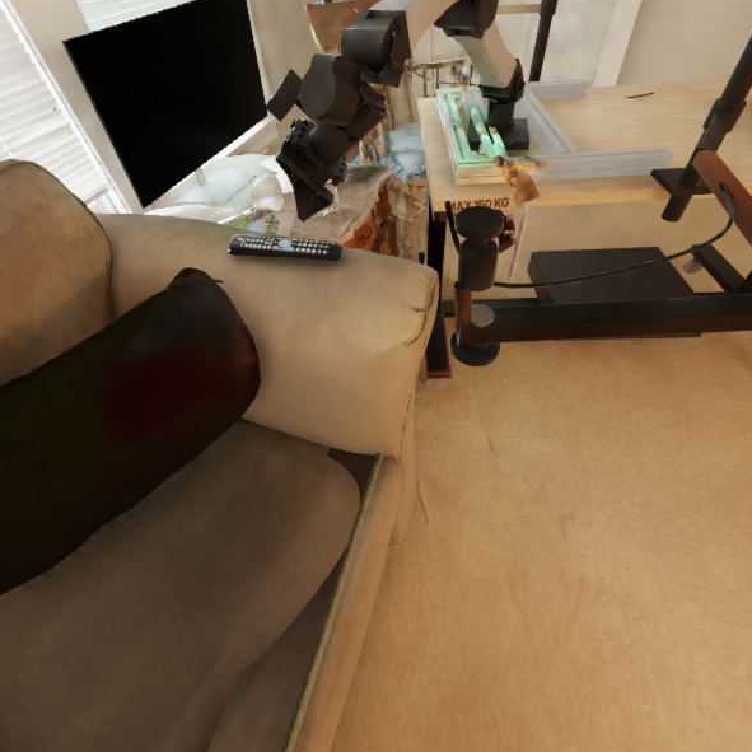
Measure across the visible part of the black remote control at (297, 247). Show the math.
Real size ~ 20.7 cm
Edge pixels: (229, 244), (342, 250)
Apparent size = sqrt((342 - 229)**2 + (250 - 244)**2) = 113 px
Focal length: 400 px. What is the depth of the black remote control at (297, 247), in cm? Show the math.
Distance from the camera = focal length * real size / apparent size = 400 * 20.7 / 113 = 73.3 cm
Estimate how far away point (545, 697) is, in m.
0.80
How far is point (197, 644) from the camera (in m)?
0.56
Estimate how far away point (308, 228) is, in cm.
105.8
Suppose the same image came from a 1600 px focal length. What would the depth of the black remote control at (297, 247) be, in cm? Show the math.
Distance from the camera = focal length * real size / apparent size = 1600 * 20.7 / 113 = 293.1 cm
